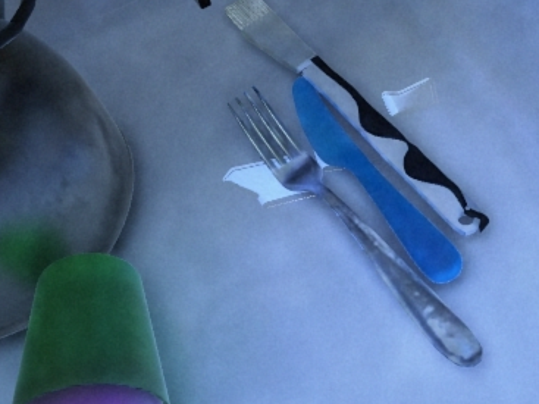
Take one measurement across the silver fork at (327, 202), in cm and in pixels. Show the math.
True span ≈ 21.1 cm
Endpoints: (235, 98), (473, 367)
Apparent span = √((473 - 235)² + (367 - 98)²) = 359 px
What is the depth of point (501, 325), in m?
0.367
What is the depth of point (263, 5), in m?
0.527
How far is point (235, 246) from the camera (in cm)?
42.9
